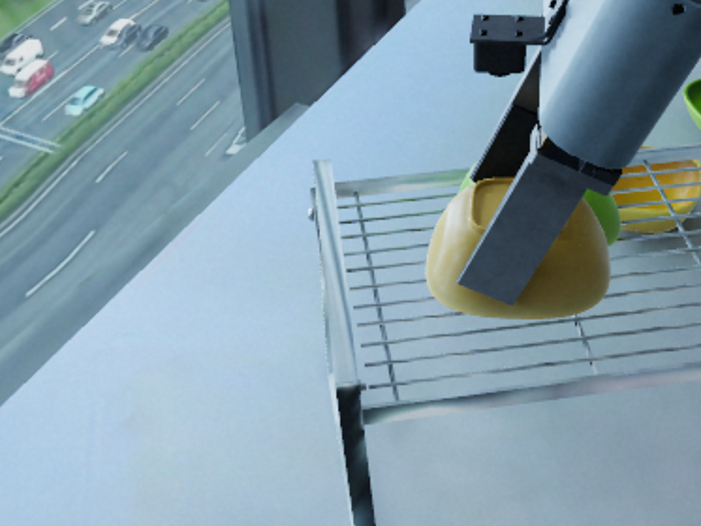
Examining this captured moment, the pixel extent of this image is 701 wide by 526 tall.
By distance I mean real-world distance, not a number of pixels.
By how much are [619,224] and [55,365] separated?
1.363ft

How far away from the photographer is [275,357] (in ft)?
3.026

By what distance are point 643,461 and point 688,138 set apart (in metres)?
0.404

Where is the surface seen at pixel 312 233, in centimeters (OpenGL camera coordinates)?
(-3.0, 2.3, -104.3)

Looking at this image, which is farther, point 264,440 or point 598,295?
point 264,440

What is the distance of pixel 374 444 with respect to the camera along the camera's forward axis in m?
0.846

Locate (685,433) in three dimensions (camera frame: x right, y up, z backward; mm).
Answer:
(215, -110, -834)

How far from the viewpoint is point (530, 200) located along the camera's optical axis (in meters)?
0.586

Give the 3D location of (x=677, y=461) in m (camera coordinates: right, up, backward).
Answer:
(0.205, -0.125, -0.814)

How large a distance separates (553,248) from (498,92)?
60.4cm

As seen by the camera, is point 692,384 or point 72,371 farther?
point 72,371

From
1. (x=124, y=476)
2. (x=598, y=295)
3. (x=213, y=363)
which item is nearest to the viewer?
(x=598, y=295)

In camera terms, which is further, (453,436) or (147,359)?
(147,359)

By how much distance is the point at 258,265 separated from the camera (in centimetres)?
101.3

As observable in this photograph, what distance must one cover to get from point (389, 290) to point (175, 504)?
246 millimetres

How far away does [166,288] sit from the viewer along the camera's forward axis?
3.271ft

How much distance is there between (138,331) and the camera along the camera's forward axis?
0.957 meters

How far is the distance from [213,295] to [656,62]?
536mm

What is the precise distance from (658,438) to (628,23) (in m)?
0.398

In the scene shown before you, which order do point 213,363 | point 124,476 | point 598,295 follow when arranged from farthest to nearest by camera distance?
point 213,363 > point 124,476 > point 598,295

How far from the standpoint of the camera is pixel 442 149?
1.136 m

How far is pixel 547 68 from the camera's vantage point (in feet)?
1.880

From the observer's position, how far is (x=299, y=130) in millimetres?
1177
